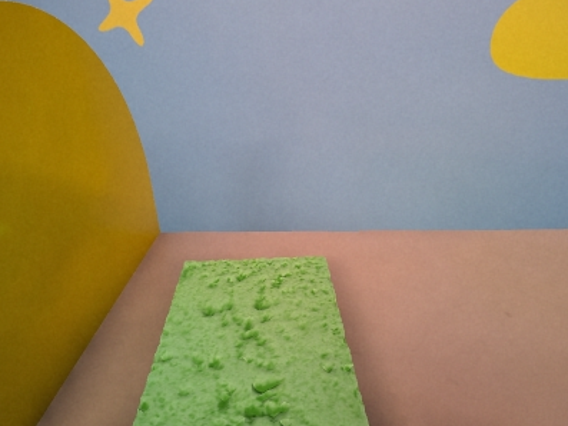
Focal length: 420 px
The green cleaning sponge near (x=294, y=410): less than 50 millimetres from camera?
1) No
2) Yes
1) No
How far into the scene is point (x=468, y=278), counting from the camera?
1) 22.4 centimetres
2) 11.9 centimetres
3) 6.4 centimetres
1) 22.4 centimetres
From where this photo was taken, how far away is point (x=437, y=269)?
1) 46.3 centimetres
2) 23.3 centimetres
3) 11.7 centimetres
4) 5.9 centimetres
2) 23.3 centimetres
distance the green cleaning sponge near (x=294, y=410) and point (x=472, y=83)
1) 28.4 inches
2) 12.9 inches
2) 12.9 inches
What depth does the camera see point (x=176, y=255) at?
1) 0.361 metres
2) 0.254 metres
2) 0.254 metres
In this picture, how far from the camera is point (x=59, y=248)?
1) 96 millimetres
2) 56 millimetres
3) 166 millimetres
3) 166 millimetres
